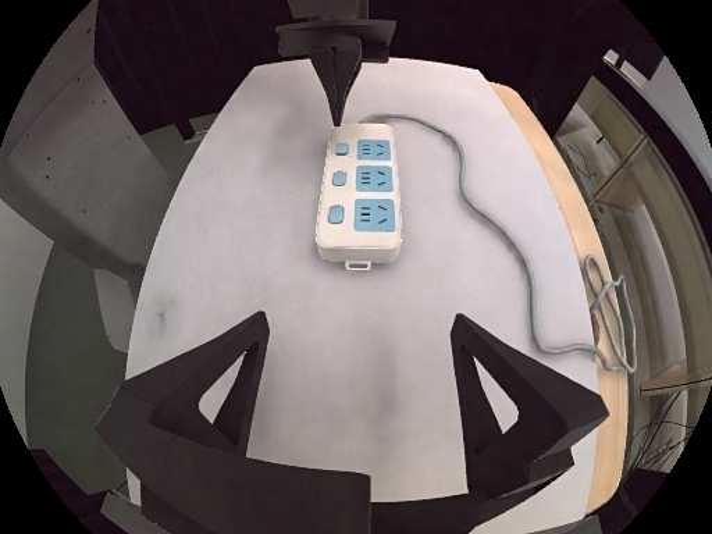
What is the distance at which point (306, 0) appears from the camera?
0.096m

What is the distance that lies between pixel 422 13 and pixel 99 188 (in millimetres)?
1479

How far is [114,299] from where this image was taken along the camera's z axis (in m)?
0.460

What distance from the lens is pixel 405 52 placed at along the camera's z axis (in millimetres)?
1071

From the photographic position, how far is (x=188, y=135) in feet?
4.162

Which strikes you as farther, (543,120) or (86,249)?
(543,120)

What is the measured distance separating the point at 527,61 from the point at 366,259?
5.700ft

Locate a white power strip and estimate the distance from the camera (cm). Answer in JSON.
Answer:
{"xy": [369, 155], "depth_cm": 24.4}

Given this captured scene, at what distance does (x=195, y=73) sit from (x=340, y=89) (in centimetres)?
174.7

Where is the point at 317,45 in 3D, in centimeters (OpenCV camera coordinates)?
(-3.2, -18.6, 15.9)

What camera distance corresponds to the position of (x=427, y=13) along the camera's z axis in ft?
2.655

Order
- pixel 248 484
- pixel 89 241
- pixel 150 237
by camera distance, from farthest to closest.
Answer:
pixel 150 237 > pixel 89 241 > pixel 248 484

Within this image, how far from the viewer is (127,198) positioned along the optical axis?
0.892ft

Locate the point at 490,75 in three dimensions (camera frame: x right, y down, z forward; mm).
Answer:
(806, -1149, 1107)

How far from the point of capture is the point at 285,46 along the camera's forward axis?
15.8cm

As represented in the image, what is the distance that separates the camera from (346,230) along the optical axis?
208 millimetres

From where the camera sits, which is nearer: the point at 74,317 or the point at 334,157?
the point at 334,157

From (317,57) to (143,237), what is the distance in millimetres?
371
